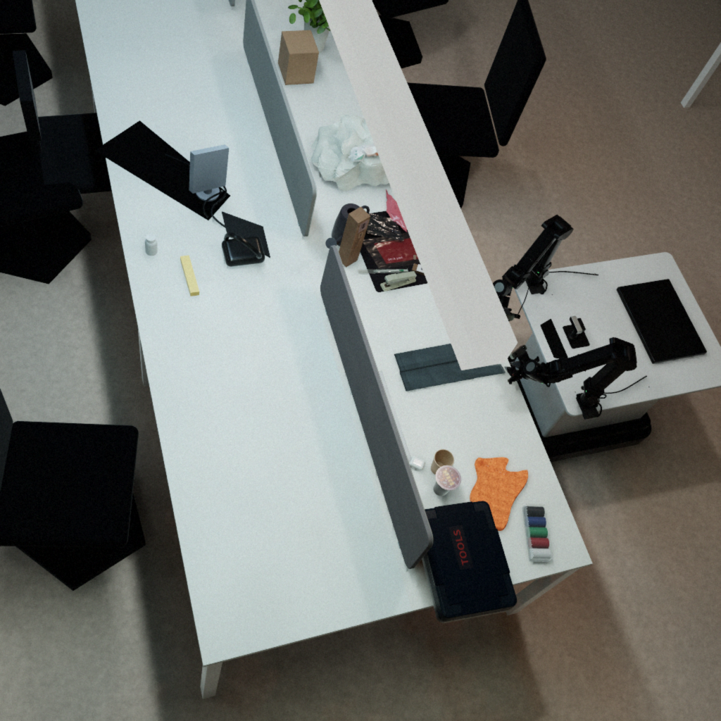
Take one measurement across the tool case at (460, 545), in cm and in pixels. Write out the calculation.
True span ≈ 38.3 cm
Endpoints: (450, 504), (478, 616)
Span in pixels = √((478 − 450)² + (616 − 504)²) = 115 px
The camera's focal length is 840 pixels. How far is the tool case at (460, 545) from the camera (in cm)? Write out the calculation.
Distance = focal length × true span ÷ span in pixels = 840 × 38.3 ÷ 115 = 279.8 cm
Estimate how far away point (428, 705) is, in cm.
338.7
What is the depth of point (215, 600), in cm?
270.8
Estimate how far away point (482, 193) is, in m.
4.86
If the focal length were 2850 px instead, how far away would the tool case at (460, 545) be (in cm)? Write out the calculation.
Distance = focal length × true span ÷ span in pixels = 2850 × 38.3 ÷ 115 = 949.2 cm
